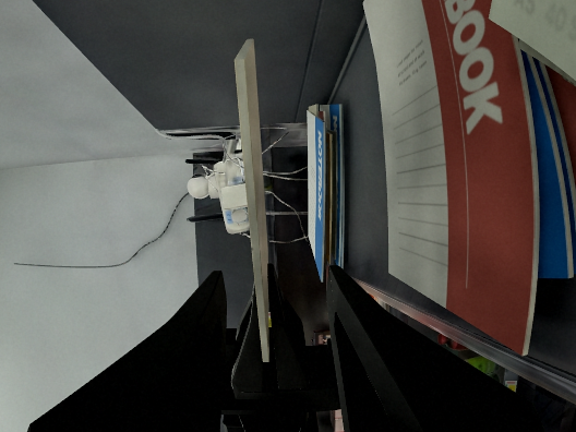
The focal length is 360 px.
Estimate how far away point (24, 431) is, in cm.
110.2
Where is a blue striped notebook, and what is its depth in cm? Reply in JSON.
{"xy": [555, 255], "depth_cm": 9.4}
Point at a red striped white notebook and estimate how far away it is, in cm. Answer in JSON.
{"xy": [481, 145], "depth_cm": 13.6}
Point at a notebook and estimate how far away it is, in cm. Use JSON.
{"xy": [330, 169], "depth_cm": 49.8}
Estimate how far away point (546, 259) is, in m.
0.10
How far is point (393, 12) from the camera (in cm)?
21.9
